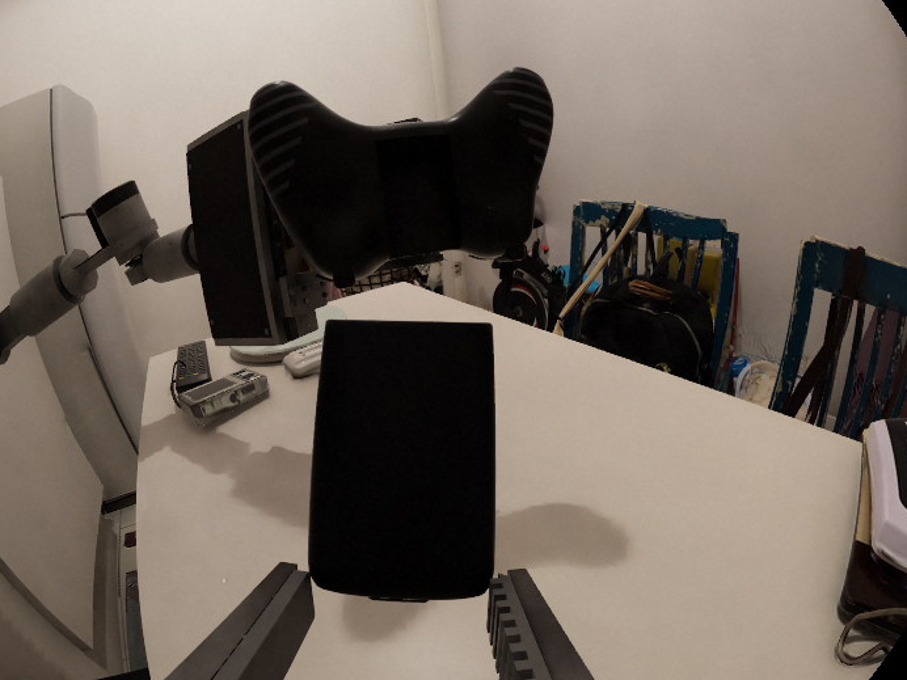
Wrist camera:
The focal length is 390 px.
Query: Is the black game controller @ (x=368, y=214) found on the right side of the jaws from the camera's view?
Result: No
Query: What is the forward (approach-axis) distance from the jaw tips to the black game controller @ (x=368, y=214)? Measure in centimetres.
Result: 9.8 cm
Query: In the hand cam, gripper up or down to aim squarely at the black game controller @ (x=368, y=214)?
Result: Up
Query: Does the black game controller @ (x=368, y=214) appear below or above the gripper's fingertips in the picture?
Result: Above
